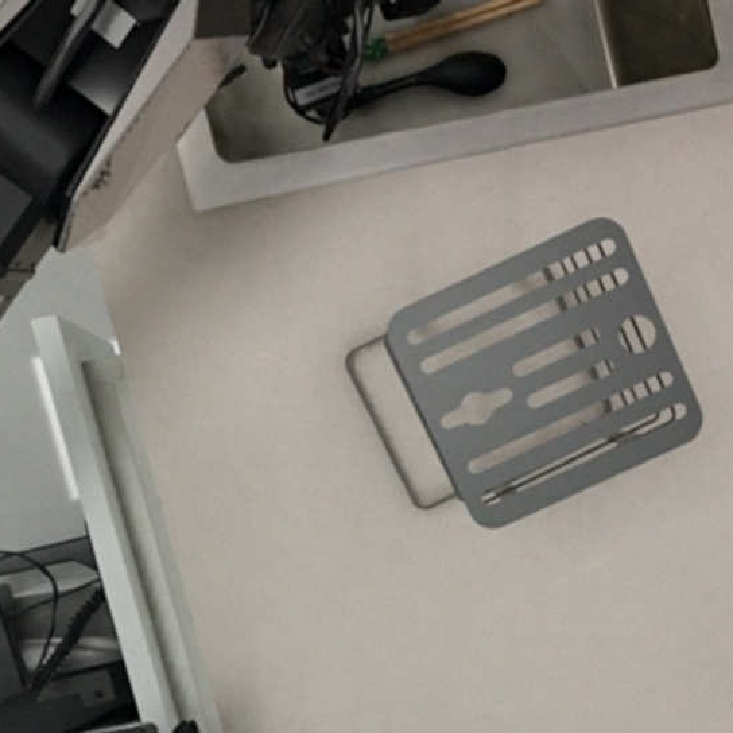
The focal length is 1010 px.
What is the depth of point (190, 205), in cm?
65.5
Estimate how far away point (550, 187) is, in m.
0.697
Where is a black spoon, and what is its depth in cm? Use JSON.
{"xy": [489, 70], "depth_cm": 85.5}
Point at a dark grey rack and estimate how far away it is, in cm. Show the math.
Location: (495, 372)
Endpoints: (473, 275), (576, 494)
Span in the image = sqrt((576 - 473)^2 + (494 - 275)^2) = 242 px
Physical span: about 11.7 cm
Distance from the camera = focal length * physical span / span in the image = 1010 * 11.7 / 242 = 48.8 cm
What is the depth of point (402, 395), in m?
0.686
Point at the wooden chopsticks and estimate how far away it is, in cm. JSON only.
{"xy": [415, 31], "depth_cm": 85.3}
